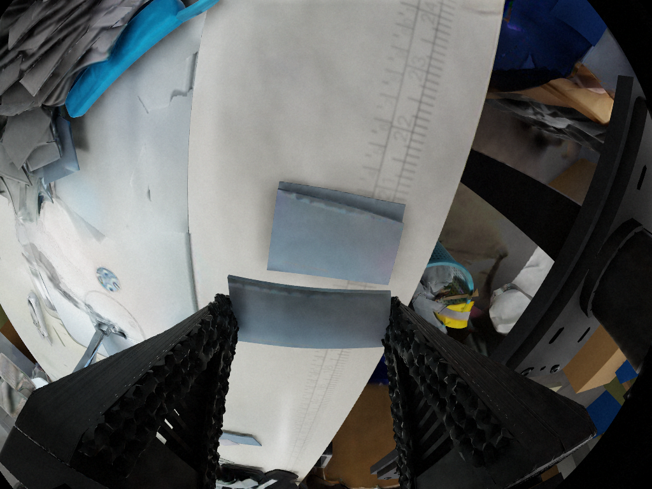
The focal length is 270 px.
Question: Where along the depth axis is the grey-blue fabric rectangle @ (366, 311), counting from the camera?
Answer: around 9.0cm

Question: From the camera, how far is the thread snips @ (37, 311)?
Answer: around 16.6cm

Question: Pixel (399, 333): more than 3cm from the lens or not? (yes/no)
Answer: yes

